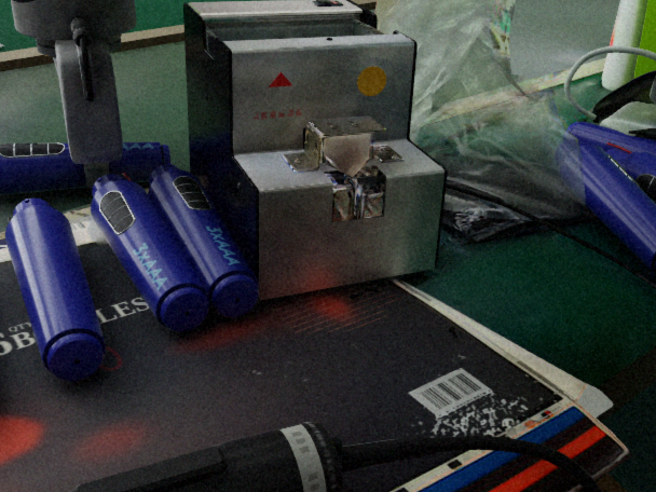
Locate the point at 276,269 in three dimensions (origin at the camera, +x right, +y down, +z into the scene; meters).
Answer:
(-0.031, 0.014, 0.505)

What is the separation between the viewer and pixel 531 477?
0.389 metres

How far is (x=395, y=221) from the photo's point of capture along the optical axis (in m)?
0.521

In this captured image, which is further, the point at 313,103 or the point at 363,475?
the point at 313,103

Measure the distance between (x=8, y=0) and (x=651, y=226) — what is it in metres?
1.043

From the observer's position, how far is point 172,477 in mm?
326

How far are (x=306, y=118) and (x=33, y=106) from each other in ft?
1.485

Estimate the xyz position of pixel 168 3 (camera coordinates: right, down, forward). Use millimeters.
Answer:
(-242, -368, 1255)

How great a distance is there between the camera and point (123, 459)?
15.63 inches

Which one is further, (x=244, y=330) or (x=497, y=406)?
(x=244, y=330)

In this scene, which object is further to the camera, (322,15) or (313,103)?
(322,15)

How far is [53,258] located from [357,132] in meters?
0.195

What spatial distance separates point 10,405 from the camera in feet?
1.413

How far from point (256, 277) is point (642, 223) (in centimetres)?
27.0

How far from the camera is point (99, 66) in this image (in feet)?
1.847

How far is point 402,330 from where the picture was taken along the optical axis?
19.47 inches

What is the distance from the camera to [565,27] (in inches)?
48.73
